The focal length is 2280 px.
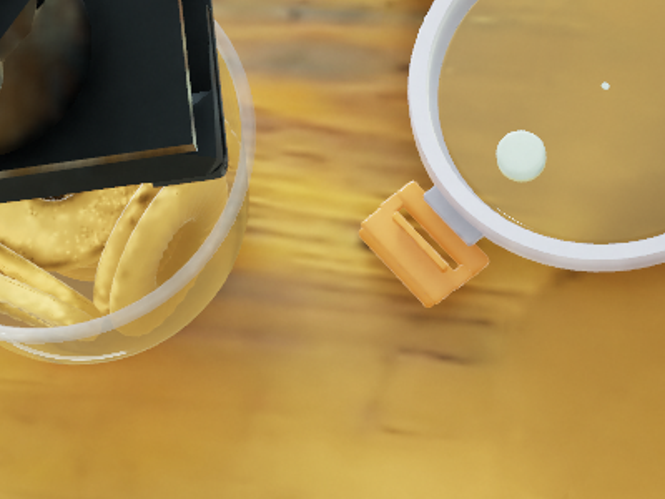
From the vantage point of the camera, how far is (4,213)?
0.665 metres

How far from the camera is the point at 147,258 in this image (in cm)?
64.9

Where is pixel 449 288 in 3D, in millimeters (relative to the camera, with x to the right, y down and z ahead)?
(35, 12, 686)

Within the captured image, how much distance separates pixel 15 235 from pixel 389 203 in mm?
116

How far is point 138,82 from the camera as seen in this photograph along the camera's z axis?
562mm

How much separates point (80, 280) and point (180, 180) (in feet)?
0.412

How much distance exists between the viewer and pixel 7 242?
663mm

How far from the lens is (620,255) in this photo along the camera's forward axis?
26.59 inches

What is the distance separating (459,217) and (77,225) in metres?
0.117

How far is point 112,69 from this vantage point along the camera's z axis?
563mm

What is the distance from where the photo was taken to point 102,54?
565mm

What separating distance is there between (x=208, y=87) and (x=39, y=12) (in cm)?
8.4

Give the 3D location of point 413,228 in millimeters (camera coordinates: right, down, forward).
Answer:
(24, -6, 692)

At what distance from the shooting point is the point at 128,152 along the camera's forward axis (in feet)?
1.829
